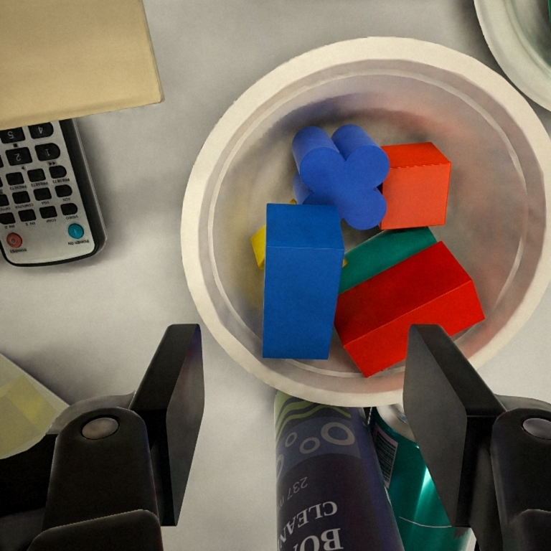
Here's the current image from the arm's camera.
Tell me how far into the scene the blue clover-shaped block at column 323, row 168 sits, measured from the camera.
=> In camera coordinates, the blue clover-shaped block at column 323, row 168 has a depth of 8.1 inches.
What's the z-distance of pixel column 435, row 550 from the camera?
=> From the lens, pixel column 435, row 550 is about 10.3 inches away.
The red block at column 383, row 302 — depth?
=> The camera sees the red block at column 383, row 302 at a depth of 8.8 inches.
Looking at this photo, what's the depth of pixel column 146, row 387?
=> The estimated depth of pixel column 146, row 387 from the camera is 3.4 inches.
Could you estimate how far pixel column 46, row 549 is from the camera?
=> From the lens, pixel column 46, row 549 is about 1.8 inches away.
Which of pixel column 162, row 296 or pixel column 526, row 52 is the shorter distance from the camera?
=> In the depth comparison of pixel column 162, row 296 and pixel column 526, row 52, the closer one is pixel column 526, row 52.
